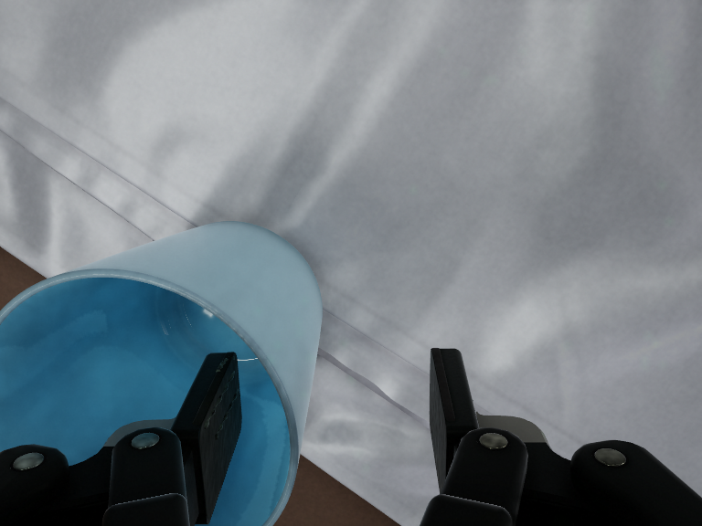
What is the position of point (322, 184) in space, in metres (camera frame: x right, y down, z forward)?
(-0.009, -0.025, 0.206)

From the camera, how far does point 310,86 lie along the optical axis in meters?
0.201

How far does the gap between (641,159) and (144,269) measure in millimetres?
141

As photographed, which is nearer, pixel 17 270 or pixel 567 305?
pixel 567 305

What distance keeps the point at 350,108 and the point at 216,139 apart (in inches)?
1.74

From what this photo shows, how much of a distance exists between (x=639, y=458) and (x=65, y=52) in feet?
0.641

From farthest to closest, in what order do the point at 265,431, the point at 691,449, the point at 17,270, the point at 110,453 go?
the point at 17,270
the point at 691,449
the point at 265,431
the point at 110,453

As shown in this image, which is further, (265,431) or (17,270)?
(17,270)

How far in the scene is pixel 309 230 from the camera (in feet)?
0.697

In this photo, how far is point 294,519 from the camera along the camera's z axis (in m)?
0.255

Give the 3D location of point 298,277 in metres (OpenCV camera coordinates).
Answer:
(-0.015, 0.004, 0.195)

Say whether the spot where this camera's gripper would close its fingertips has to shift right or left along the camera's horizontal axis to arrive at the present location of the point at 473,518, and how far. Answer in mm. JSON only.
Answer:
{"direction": "right", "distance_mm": 21}

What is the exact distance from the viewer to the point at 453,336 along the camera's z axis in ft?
0.714

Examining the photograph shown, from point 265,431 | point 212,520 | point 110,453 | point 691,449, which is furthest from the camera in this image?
point 691,449

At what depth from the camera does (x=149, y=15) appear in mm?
199

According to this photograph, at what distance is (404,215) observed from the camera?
209mm

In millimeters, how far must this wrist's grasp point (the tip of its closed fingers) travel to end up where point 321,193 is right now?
66

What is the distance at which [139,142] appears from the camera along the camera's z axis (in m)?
0.212

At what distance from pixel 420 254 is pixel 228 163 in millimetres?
68

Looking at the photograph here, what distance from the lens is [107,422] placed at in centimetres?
19.2

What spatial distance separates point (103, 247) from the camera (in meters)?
0.230

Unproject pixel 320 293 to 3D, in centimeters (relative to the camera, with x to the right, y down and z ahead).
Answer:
(-1.0, 1.0, 21.7)

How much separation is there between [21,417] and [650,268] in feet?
0.594

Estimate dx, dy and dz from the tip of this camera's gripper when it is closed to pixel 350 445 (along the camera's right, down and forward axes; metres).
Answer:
(0.004, 0.035, 0.070)

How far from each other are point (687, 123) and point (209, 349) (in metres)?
0.166

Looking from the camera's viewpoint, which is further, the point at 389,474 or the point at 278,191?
the point at 389,474

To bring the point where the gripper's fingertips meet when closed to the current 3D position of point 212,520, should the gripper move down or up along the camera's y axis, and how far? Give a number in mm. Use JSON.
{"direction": "down", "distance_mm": 36}
